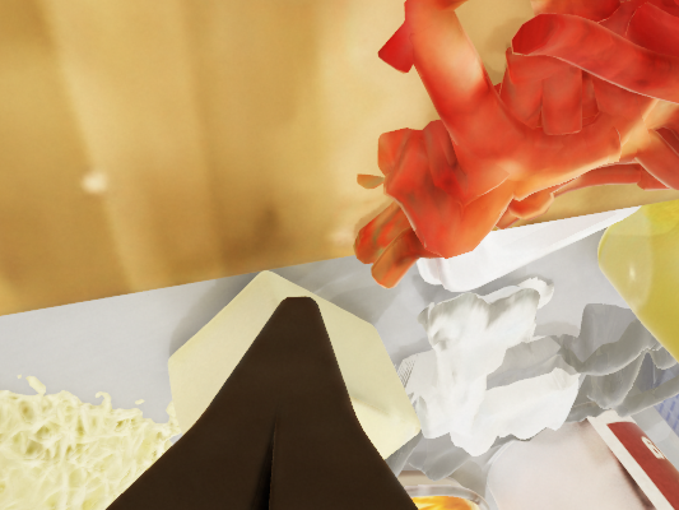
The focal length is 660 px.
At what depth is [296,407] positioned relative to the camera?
65mm

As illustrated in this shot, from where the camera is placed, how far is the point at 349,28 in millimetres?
105

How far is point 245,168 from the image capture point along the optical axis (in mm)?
119

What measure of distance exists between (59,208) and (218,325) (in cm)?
21.9

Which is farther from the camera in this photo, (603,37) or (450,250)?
(450,250)

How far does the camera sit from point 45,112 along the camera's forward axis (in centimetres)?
10.3

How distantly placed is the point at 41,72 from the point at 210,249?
0.149ft

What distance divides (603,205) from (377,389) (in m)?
0.195

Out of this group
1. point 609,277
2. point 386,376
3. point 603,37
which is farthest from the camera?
point 609,277

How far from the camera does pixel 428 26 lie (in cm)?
10.6

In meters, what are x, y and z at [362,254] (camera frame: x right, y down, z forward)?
(0.005, 0.000, 0.136)

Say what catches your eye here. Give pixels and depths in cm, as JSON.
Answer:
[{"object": "red pepper strip", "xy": [530, 38], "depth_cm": 8.7}, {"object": "crumpled white plastic bag", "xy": [469, 418], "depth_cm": 41.4}]

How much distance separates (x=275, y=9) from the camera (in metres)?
0.100

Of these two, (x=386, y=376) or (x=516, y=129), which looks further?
(x=386, y=376)

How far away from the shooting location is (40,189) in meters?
0.112

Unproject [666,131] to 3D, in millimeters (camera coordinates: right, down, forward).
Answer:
(63, -24, 127)

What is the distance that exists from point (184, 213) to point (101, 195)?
0.049 ft

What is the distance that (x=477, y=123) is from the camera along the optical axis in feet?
0.373
